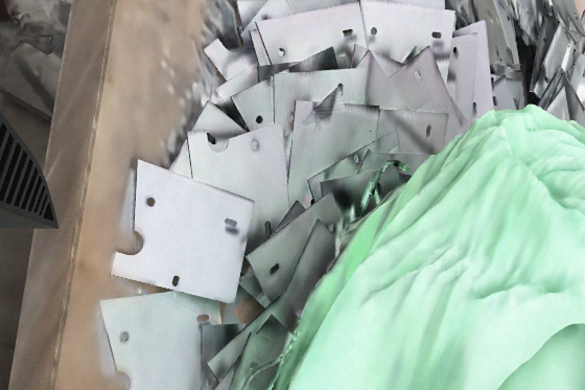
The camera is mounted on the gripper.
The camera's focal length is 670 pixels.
1. Compute the x-y correction (gripper frame, no approach) needed to point the gripper at the spot at <581, 155>. (in m)
Right: 0.191 m, up: 0.072 m
2. How far forward of the tool tip is the spot at <484, 191>, along the tool axis? (in m)
Roughly 0.134 m
3. In the end effector's frame, what displacement reaches the spot at <581, 328>? (in m)
Right: 0.182 m, down: 0.008 m, forward: 0.133 m
4. Compute the distance along the gripper's forward axis from the finger tips to the spot at <581, 155>. (in m)
Roughly 0.155 m
